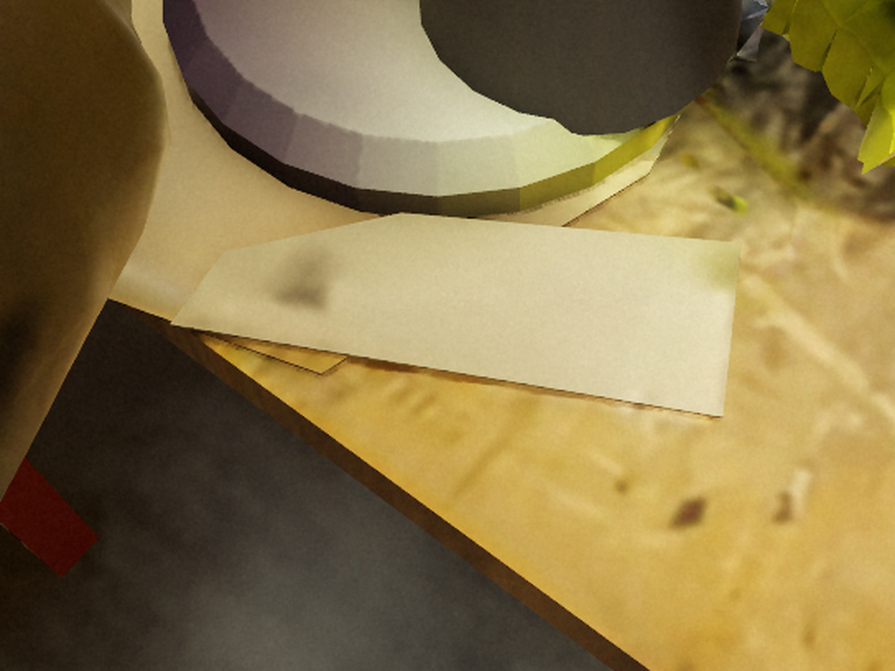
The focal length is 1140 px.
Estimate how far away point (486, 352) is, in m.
0.248
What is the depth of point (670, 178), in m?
0.279
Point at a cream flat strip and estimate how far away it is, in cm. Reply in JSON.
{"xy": [466, 296], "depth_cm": 25.5}
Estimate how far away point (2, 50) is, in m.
0.092
